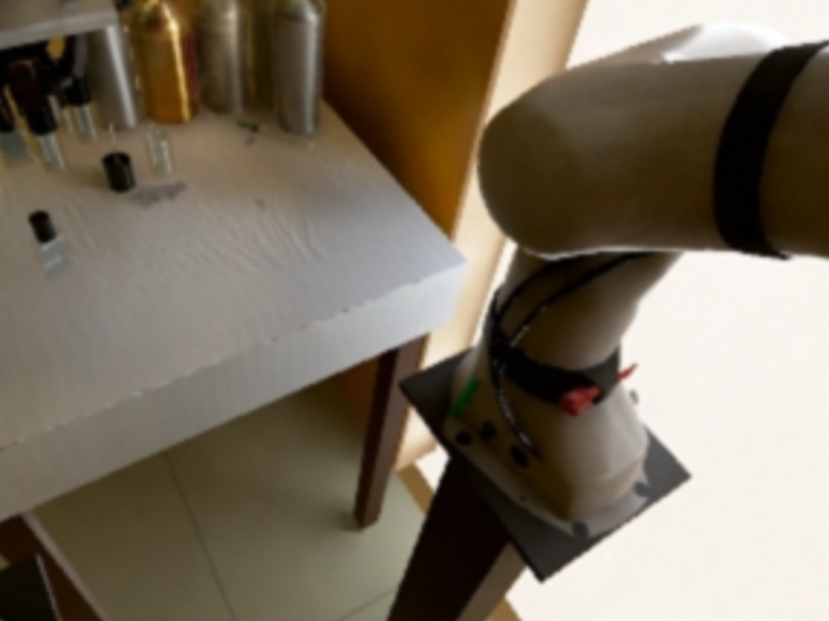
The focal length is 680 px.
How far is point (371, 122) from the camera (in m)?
1.06
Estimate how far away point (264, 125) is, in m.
0.95
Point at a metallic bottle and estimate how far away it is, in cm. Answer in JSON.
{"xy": [220, 24], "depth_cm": 84.6}
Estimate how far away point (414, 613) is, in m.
1.08
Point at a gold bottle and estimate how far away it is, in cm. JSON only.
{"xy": [166, 36], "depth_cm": 82.3}
